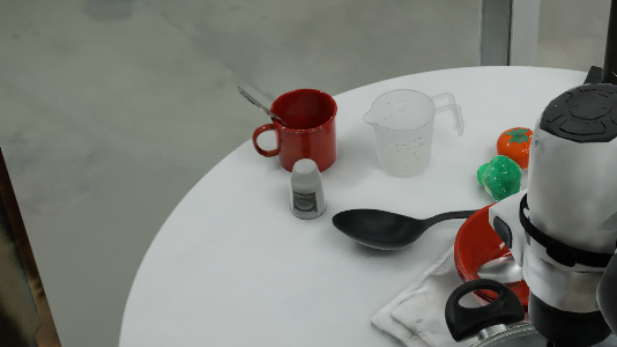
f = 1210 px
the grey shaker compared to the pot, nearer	pot
